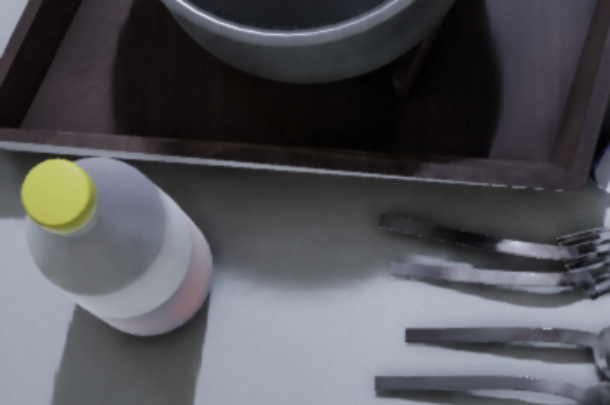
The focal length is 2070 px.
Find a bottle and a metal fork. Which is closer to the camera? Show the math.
Bottle: at (132, 286), depth ≈ 101.8 cm
Metal fork: at (432, 230), depth ≈ 116.2 cm
Depths: 101.8 < 116.2
Closer: bottle
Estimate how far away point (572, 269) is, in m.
1.163
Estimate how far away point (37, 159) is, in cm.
119.2
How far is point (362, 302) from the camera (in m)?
1.165
